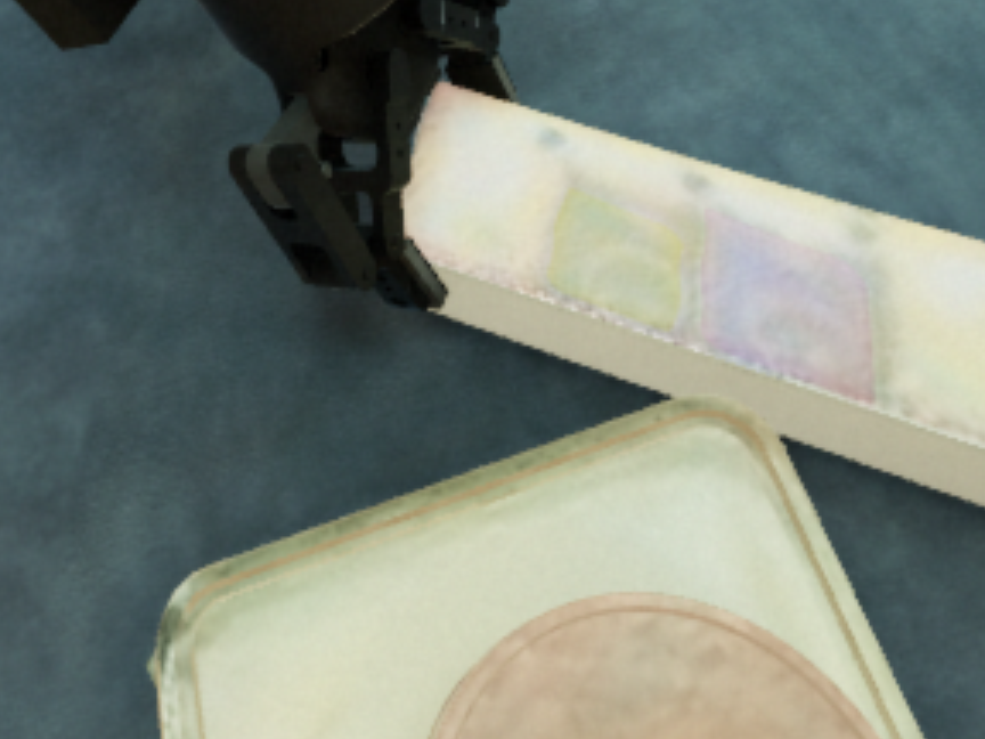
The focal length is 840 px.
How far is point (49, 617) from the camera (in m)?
0.30
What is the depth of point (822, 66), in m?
0.40
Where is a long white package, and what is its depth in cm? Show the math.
Pixel: (774, 319)
Endpoints: (816, 447), (883, 216)
Apparent size = √((883 − 816)² + (447 − 216)²) = 241 px
True size ≈ 8.9 cm
Depth = focal length × true size / apparent size = 840 × 8.9 / 241 = 31.0 cm
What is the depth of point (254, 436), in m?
0.33
